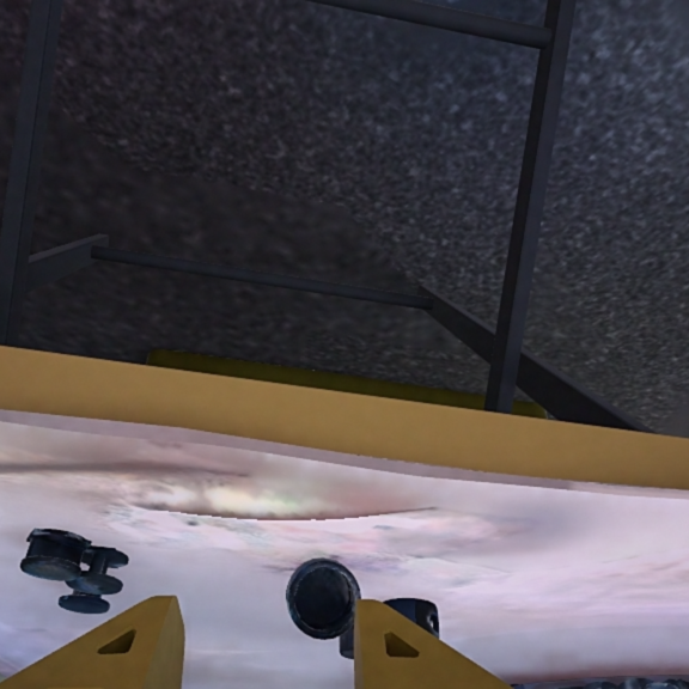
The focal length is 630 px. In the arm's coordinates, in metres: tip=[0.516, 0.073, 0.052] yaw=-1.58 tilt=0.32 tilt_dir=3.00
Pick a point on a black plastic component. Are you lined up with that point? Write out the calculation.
Black plastic component: pixel (99, 583)
Where the gripper would land: (276, 519)
Offset right in the picture ≈ -0.042 m
Offset up in the picture ≈ -0.032 m
Picture right, in the arm's axes = (cos(yaw), sin(yaw)) = (cos(-1.58), sin(-1.58)) = (-0.009, -1.000)
Picture up, in the arm's axes = (-sin(yaw), cos(yaw)) = (1.000, -0.009)
Move = offset right × picture right + offset up × picture up = -0.042 × (-0.009, -1.000) + (-0.032) × (1.000, -0.009) = (-0.032, 0.042) m
Goal = tip + move = (0.516, 0.073) + (-0.032, 0.042) = (0.484, 0.115) m
Length of the move = √((-0.032)² + 0.042²) = 0.053 m
Lined up (within 0.02 m)? 0.053 ≥ 0.02, so no
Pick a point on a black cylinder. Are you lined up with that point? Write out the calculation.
Black cylinder: pixel (327, 607)
Where the gripper would land: (276, 519)
Offset right in the picture ≈ 0.010 m
Offset up in the picture ≈ -0.037 m
Picture right, in the arm's axes = (cos(yaw), sin(yaw)) = (cos(-1.58), sin(-1.58)) = (-0.009, -1.000)
Picture up, in the arm's axes = (-sin(yaw), cos(yaw)) = (1.000, -0.009)
Move = offset right × picture right + offset up × picture up = 0.010 × (-0.009, -1.000) + (-0.037) × (1.000, -0.009) = (-0.037, -0.010) m
Goal = tip + move = (0.516, 0.073) + (-0.037, -0.010) = (0.479, 0.063) m
Length of the move = √((-0.037)² + (-0.010)²) = 0.038 m
Lined up (within 0.02 m)? 0.038 ≥ 0.02, so no
